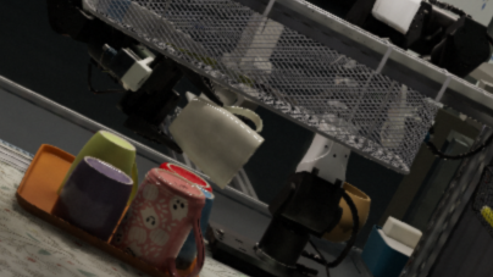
the white mug near <204, 139> how wide Answer: In reality, the white mug near <204, 139> is 0.10 m wide.
Which object lies further away from the lens, the white mesh basket near <291, 117> or the purple mug near <100, 208>? Answer: Comparing how far the white mesh basket near <291, 117> and the purple mug near <100, 208> are from the camera, the farther is the purple mug.
